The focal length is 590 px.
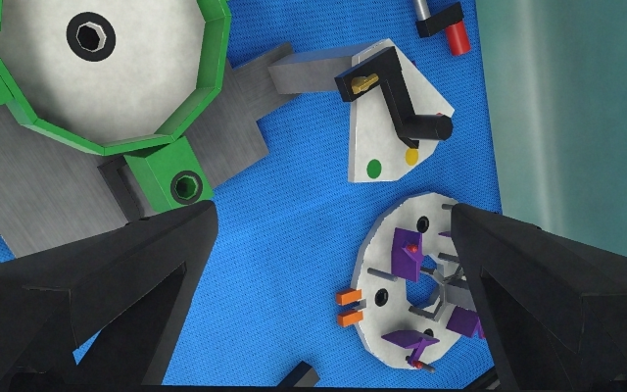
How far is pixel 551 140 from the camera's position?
1.750 ft

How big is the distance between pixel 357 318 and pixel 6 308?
1.273 ft

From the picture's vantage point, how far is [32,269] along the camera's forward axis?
0.343 ft

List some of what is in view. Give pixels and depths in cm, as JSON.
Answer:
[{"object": "crank", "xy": [458, 31], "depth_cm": 48.5}, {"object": "round whitish plate", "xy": [394, 318], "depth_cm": 48.7}]

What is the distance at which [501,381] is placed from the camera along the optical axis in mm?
133

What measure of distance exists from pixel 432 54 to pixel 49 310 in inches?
17.53

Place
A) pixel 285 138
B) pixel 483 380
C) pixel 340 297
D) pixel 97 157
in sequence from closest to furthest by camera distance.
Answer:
pixel 97 157 → pixel 285 138 → pixel 340 297 → pixel 483 380

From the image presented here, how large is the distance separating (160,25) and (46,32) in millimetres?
57

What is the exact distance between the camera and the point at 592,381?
9.2 centimetres

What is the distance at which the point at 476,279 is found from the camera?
147mm

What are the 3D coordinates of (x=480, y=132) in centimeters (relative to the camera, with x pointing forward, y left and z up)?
(53.9, -15.1, 5.7)

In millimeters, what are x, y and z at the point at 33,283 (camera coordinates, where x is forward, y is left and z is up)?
(98, 46, -14)

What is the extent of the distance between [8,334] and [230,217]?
1.022ft

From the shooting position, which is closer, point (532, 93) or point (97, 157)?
point (97, 157)

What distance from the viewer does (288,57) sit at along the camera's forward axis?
15.43 inches

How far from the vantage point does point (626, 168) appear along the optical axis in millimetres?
500

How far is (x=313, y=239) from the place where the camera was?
17.36 inches

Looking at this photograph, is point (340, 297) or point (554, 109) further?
point (554, 109)
